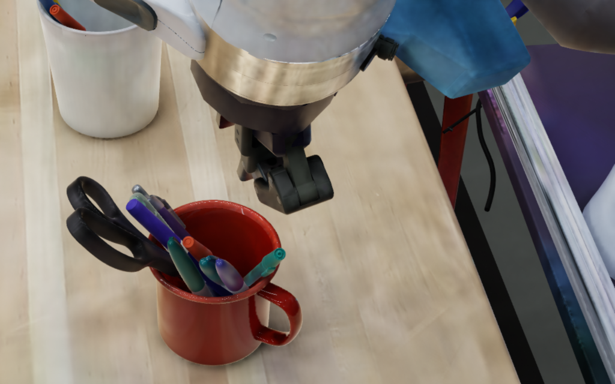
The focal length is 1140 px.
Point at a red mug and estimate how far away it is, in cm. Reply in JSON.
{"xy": [238, 322], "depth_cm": 76.4}
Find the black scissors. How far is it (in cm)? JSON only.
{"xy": [78, 225], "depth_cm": 66.9}
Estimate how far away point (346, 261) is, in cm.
87.3
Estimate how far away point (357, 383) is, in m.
0.795
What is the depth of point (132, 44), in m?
0.878
